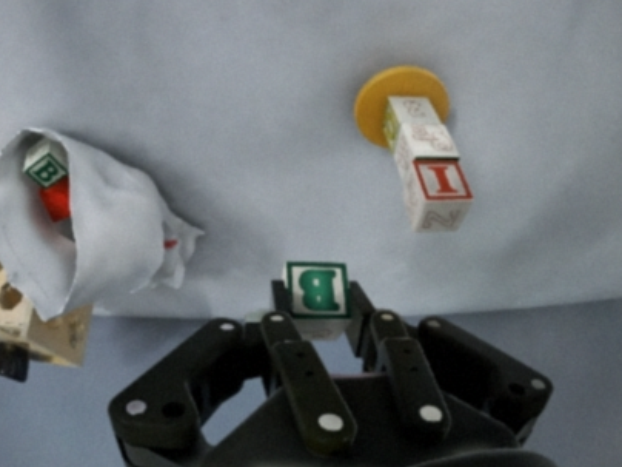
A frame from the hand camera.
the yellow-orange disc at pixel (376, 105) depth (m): 0.232
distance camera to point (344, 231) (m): 0.396
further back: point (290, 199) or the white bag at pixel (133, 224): point (290, 199)
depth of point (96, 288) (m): 0.211
